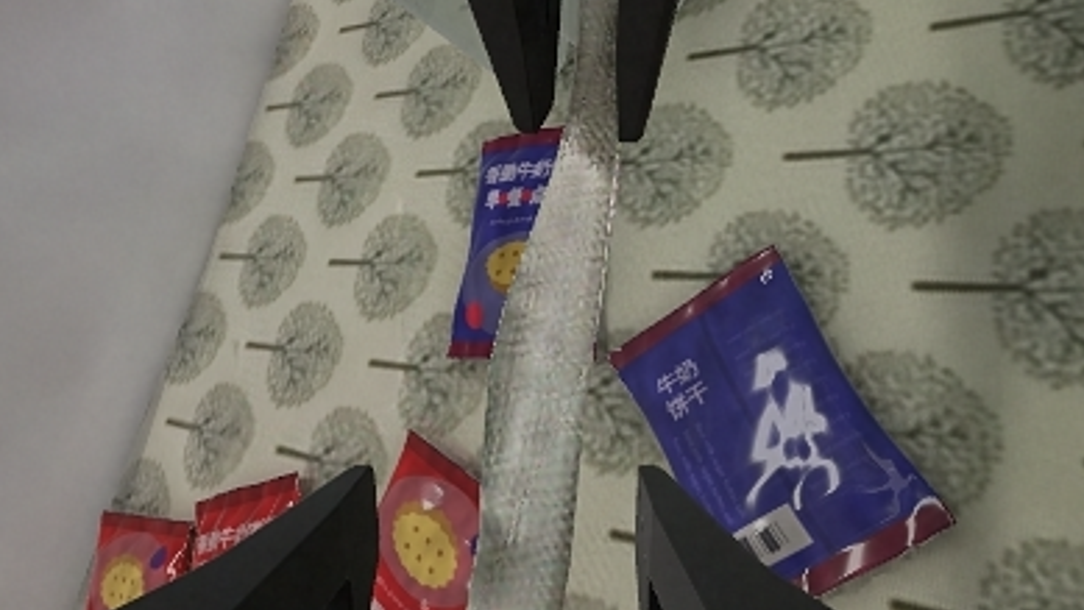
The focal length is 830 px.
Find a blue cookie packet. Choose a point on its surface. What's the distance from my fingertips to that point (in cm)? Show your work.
Where the fingertips would meet: pixel (506, 506), depth ≈ 11.2 cm
Blue cookie packet: pixel (720, 405), depth ≈ 25.6 cm
Forward = object depth − fingertip depth = 25.6 − 11.2 = 14.4 cm
Right of the fingertips ≈ 5.7 cm
Down from the fingertips ≈ 2.2 cm
Straight-line distance = √(forward² + right² + down²) = √(14.4² + 5.7² + 2.2²) = 15.6 cm
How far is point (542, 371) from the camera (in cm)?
11.8
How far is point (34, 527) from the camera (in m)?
0.41
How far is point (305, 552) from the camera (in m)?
0.08
